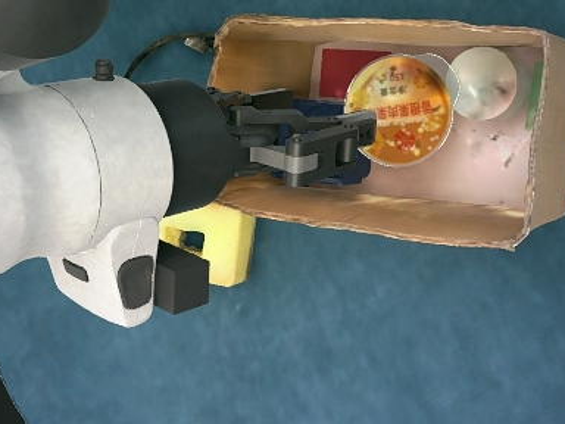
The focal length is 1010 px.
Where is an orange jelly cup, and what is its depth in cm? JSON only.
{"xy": [396, 96], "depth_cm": 75.5}
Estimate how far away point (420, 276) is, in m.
0.821
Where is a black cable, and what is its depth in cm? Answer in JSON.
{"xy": [200, 46], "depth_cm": 89.8}
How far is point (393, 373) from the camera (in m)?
0.838
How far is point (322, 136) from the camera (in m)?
0.558
